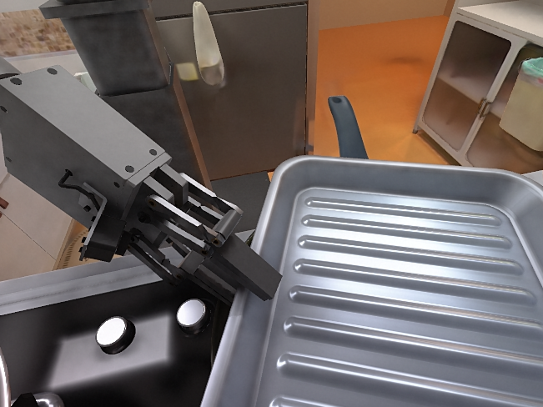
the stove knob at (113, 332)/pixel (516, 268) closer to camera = pixel (516, 268)
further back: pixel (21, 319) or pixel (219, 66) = pixel (219, 66)
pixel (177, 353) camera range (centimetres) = 39.1
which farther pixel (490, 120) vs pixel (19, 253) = pixel (490, 120)
